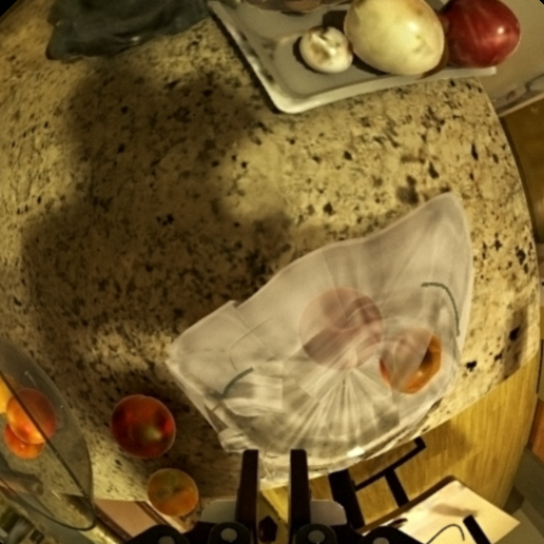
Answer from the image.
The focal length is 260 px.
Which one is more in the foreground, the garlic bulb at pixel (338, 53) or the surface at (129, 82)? garlic bulb at pixel (338, 53)
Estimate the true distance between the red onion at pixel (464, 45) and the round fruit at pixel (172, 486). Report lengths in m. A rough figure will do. 0.51
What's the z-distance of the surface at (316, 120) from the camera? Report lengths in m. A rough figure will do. 0.20
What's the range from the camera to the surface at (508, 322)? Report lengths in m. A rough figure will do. 0.22
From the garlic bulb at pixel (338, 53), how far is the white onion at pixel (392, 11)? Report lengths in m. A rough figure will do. 0.06
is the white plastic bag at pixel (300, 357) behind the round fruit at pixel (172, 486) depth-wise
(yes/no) no
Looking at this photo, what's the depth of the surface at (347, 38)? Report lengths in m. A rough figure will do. 0.15
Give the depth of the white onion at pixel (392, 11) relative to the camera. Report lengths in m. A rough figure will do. 0.11
